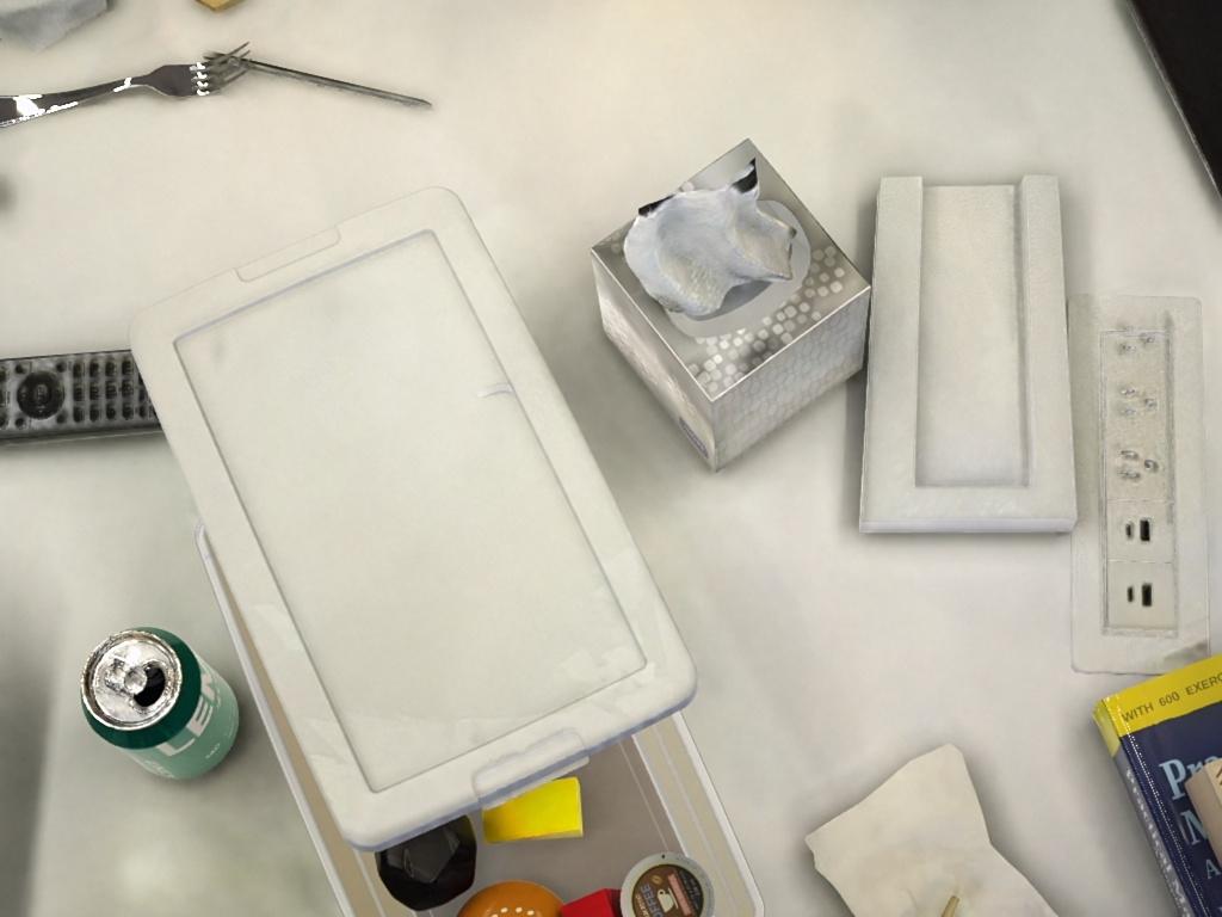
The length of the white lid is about 34 centimetres.
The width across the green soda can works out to 6 centimetres.
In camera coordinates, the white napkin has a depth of 127 centimetres.
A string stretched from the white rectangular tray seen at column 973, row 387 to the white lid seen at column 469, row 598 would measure 34 centimetres.
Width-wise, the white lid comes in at 20 centimetres.
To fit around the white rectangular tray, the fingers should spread 12 centimetres.
